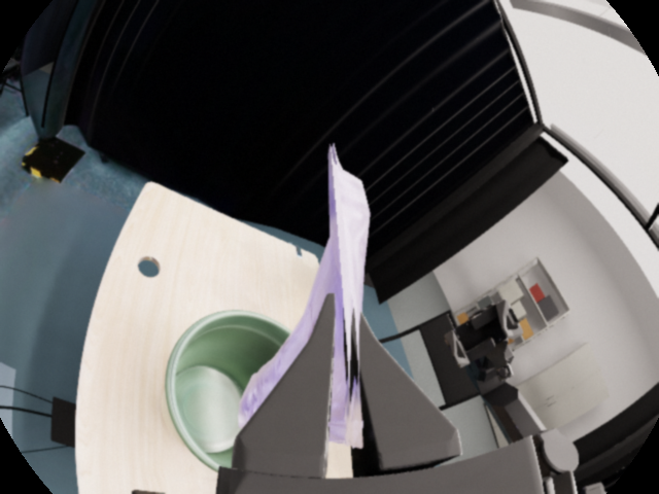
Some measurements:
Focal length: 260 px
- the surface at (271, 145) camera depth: 132.9 centimeters
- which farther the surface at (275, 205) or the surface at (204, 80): the surface at (275, 205)
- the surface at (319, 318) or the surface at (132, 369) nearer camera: the surface at (319, 318)
